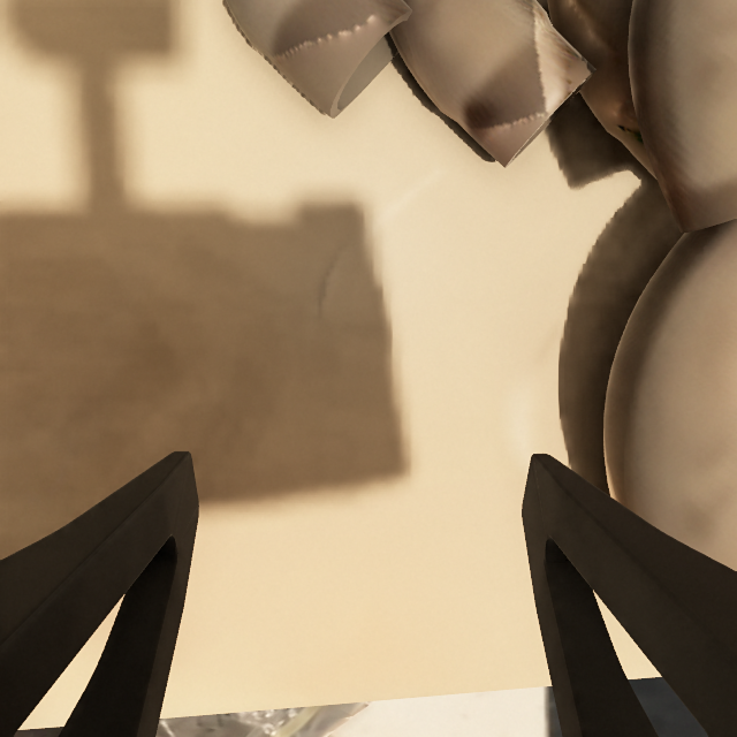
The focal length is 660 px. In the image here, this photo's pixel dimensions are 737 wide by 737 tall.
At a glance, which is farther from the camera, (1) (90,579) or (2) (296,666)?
(2) (296,666)

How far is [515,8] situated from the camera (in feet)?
0.550

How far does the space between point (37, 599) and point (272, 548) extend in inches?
4.64

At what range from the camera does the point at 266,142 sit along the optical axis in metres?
0.188

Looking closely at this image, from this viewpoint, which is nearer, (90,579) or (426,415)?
(90,579)

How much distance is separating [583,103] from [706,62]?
0.064 metres

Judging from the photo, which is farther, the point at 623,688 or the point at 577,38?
the point at 577,38

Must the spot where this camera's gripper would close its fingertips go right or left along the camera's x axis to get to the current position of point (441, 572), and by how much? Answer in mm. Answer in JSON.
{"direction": "right", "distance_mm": 22}

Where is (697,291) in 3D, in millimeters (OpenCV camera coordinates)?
(82, -19, 165)

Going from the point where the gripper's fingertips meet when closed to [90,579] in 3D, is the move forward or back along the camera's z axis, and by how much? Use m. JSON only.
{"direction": "back", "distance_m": 0.044}

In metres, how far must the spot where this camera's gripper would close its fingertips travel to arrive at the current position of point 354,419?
0.068

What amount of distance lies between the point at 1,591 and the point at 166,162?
14.2cm

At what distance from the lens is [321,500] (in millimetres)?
183

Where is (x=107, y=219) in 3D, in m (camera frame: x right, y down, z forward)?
(-0.071, -0.040, 0.179)

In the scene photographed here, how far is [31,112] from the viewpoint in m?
0.178

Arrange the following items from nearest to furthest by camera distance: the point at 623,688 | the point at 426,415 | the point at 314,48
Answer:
the point at 623,688
the point at 314,48
the point at 426,415

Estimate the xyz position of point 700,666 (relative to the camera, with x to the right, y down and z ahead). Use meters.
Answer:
(0.031, 0.028, 0.062)

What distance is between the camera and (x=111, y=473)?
0.174 m

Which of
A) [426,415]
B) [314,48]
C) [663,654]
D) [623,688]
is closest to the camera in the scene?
[663,654]

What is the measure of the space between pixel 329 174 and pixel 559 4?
79mm

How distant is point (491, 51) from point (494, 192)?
0.042m

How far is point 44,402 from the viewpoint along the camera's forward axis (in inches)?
6.81

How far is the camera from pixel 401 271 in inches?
7.53

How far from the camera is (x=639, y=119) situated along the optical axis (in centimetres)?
15.8

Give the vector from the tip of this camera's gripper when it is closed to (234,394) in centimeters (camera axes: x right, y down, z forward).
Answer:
(-3.5, -1.3, 6.3)

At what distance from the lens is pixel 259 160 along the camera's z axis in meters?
0.187

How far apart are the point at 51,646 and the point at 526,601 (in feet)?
0.495
